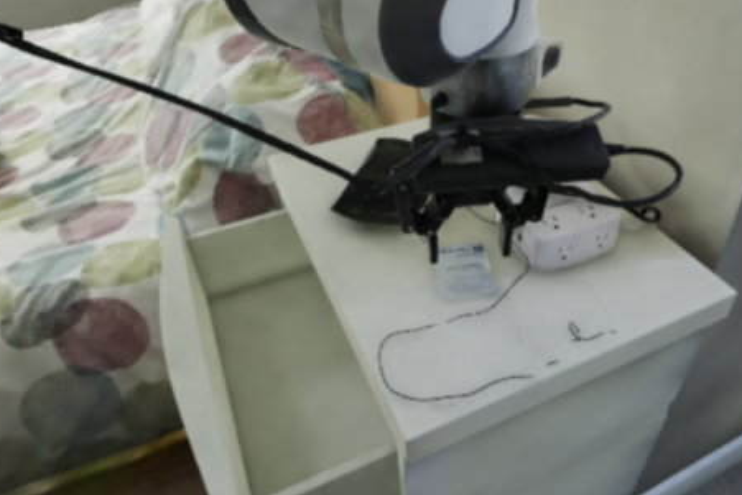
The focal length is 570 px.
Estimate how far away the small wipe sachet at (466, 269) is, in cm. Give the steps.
Actual size ≈ 5.8 cm
Edge pixels: (434, 274), (490, 267)
Apparent size = √((490 − 434)² + (274 − 267)²) = 56 px
Depth = focal length × actual size / apparent size = 570 × 5.8 / 56 = 59.0 cm
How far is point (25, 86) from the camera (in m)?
1.587
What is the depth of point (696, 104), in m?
0.586
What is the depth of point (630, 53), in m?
0.651
